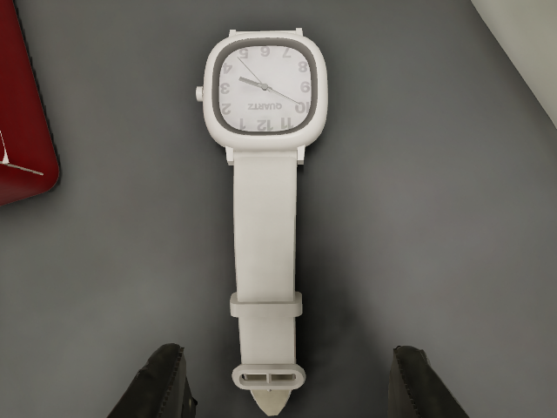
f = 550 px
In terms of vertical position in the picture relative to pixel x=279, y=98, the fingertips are further down.
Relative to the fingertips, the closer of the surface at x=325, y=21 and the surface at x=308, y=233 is the surface at x=308, y=233.
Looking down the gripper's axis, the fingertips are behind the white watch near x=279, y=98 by 7.1cm.
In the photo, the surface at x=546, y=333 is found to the right of the gripper.
